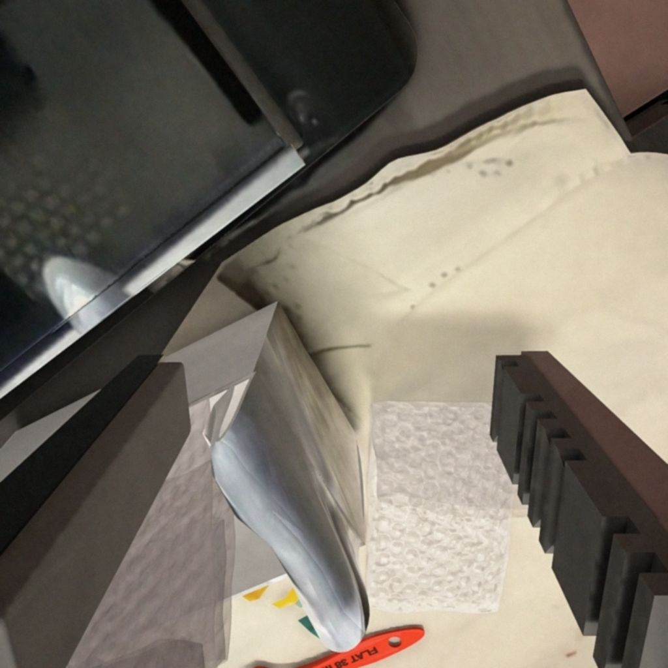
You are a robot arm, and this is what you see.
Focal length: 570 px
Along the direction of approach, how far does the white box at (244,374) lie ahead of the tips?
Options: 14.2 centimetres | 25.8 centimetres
14.2 centimetres
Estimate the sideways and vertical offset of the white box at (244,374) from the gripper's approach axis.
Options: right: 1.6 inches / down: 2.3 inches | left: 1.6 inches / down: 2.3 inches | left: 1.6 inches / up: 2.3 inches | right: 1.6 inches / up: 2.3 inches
left: 1.6 inches / down: 2.3 inches
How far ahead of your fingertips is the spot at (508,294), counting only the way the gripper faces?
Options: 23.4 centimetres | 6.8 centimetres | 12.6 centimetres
23.4 centimetres
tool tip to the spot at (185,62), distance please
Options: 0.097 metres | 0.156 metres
0.156 metres
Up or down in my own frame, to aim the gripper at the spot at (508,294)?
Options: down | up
down
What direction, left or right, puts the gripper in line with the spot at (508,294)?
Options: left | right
right
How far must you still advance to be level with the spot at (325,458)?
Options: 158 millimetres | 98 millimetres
158 millimetres
